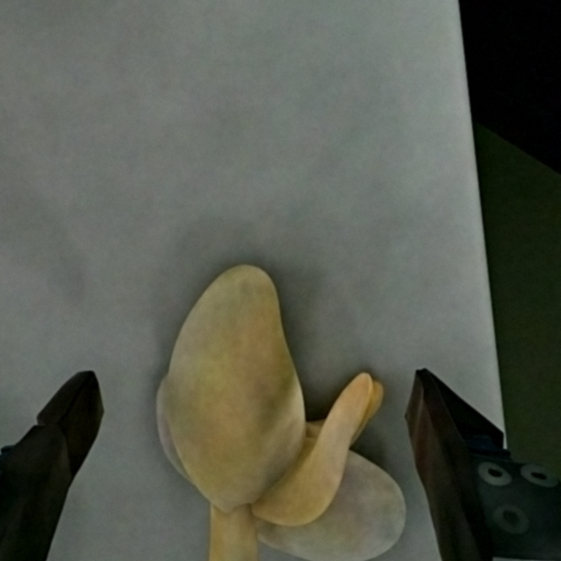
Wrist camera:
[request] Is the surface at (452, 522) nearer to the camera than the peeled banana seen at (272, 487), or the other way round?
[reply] the surface at (452, 522)
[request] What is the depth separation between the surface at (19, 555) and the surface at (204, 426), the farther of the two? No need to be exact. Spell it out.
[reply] five centimetres
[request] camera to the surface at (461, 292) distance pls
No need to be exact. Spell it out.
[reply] nineteen centimetres
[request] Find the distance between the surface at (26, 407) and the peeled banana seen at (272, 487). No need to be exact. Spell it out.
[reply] ten centimetres
